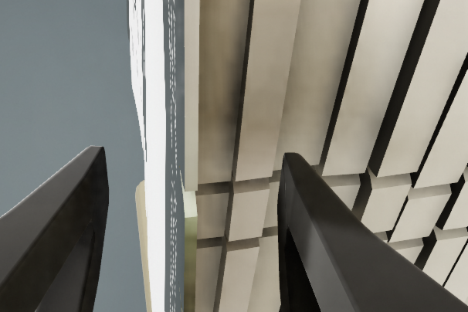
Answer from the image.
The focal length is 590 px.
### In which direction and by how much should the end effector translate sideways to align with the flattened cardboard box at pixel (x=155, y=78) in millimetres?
15 millimetres to the left

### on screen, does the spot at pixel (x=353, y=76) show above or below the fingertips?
above

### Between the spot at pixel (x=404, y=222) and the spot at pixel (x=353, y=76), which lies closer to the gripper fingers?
the spot at pixel (x=353, y=76)

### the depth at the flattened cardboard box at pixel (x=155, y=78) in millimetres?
around 178 millimetres

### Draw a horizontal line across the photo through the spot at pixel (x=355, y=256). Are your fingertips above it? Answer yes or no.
yes

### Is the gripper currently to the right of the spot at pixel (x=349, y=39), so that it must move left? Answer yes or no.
no

